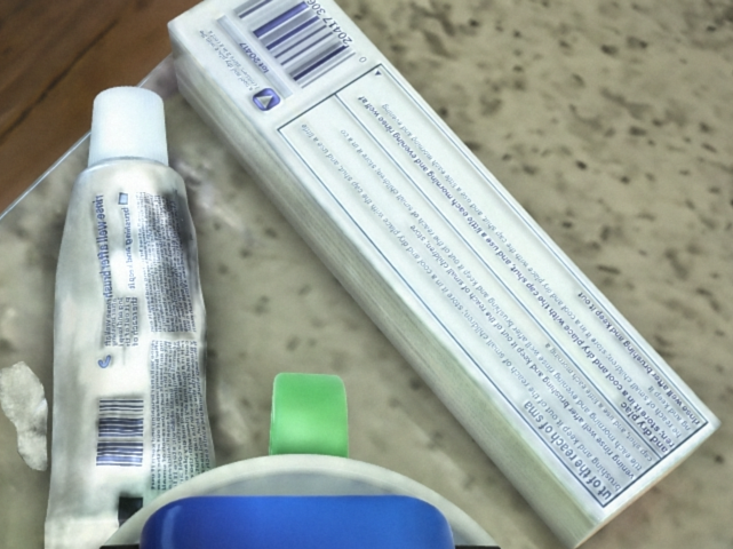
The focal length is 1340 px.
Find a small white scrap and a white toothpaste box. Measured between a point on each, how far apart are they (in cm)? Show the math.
Small white scrap: pixel (26, 392), depth ≈ 29.5 cm
White toothpaste box: pixel (291, 106), depth ≈ 29.1 cm
Difference in the image plane ≈ 8.5 cm
Depth difference = 29.5 - 29.1 = 0.4 cm
Straight-line distance = √(difference in the image plane² + depth difference²) = √(8.5² + 0.4²) = 8.5 cm
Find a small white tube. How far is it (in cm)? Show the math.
Position in the image: (129, 429)
Opposite edges: (53, 354), (205, 360)
Apparent size = √((205 - 53)² + (360 - 354)²) = 152 px
Real size ≈ 3.3 cm
Depth = focal length · real size / apparent size = 1340 · 3.3 / 152 = 29.1 cm
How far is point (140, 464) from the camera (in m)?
0.284
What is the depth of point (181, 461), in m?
0.285
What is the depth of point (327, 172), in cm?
28.5
